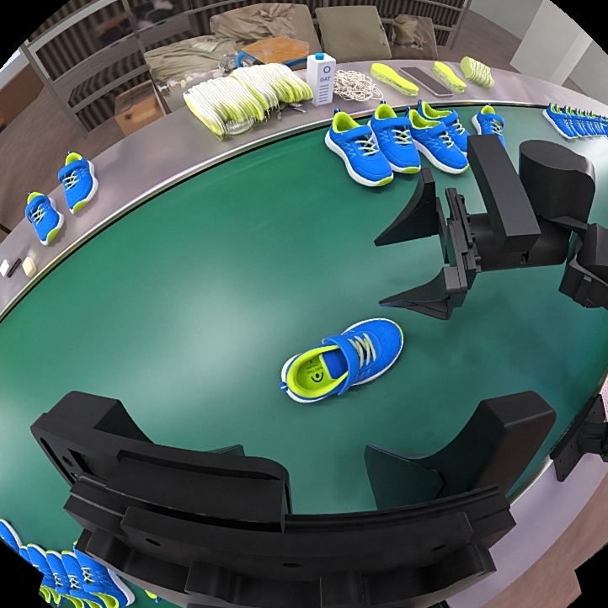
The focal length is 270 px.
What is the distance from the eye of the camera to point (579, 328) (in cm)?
36.7

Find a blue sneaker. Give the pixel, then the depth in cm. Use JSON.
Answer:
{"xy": [446, 156], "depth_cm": 42.0}

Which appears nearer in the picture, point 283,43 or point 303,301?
point 303,301

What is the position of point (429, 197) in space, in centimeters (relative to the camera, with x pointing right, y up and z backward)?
(11.9, 10.2, -22.5)

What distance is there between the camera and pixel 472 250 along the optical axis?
181 millimetres

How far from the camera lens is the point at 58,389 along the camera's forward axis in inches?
13.23

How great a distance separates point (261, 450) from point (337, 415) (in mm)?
114

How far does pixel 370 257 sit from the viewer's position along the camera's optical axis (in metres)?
0.40

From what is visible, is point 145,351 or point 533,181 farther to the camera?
point 145,351

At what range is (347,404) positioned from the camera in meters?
0.34

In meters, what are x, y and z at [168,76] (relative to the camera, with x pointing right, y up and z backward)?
(-0.850, 1.417, -1.108)

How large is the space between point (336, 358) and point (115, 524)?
0.948 ft

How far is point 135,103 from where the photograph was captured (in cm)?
86.9

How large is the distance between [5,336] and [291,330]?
70.2 centimetres

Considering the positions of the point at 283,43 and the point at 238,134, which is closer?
the point at 238,134

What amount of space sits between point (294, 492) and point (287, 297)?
0.28m

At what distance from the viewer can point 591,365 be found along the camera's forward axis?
34.5 centimetres

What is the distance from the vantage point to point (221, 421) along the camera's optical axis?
335 mm
